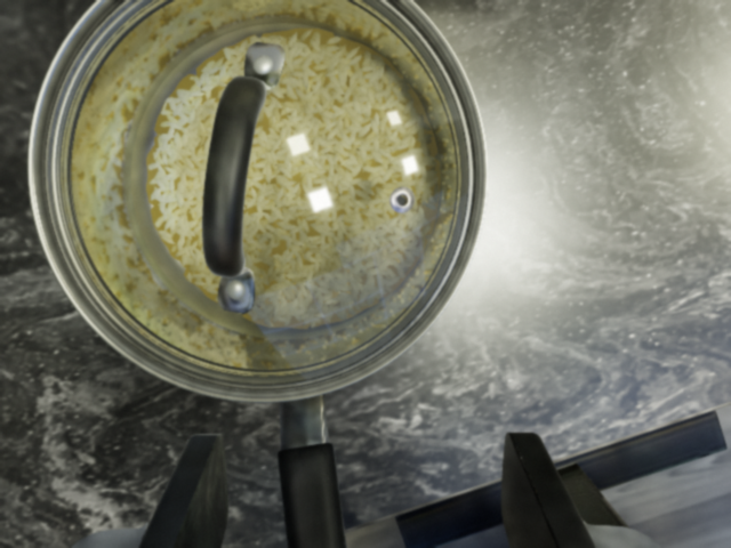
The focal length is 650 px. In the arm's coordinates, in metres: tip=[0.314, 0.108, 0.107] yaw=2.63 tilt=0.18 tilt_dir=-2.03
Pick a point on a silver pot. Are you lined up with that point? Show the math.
Silver pot: pixel (311, 518)
Spot straight below the gripper: (368, 343)
Error right in the picture ≈ -0.022 m
Error up in the picture ≈ -0.067 m
Picture right, in the arm's axes = (cos(yaw), sin(yaw)) = (cos(2.63), sin(2.63)) = (-0.872, 0.490)
Picture up, in the arm's axes = (-sin(yaw), cos(yaw)) = (-0.490, -0.872)
Move = error right × picture right + error up × picture up = -0.022 × (-0.872, 0.490) + (-0.067) × (-0.490, -0.872) = (0.052, 0.048) m
Target = tip + move = (0.314, 0.108) + (0.052, 0.048) = (0.366, 0.156) m
Distance to move = √(0.052² + 0.048²) = 0.071 m
Lined up (within 0.02 m)? 0.071 ≥ 0.02, so no
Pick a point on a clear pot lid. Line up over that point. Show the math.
Clear pot lid: pixel (166, 183)
Spot straight below the gripper: (368, 343)
Error right in the picture ≈ -0.074 m
Error up in the picture ≈ 0.062 m
Picture right, in the arm's axes = (cos(yaw), sin(yaw)) = (cos(2.63), sin(2.63)) = (-0.872, 0.490)
Picture up, in the arm's axes = (-sin(yaw), cos(yaw)) = (-0.490, -0.872)
Move = error right × picture right + error up × picture up = -0.074 × (-0.872, 0.490) + 0.062 × (-0.490, -0.872) = (0.034, -0.090) m
Target = tip + move = (0.314, 0.108) + (0.034, -0.090) = (0.348, 0.018) m
Distance to move = √(0.034² + (-0.090)²) = 0.096 m
Lined up before moving (within 0.02 m)? 0.096 ≥ 0.02, so no
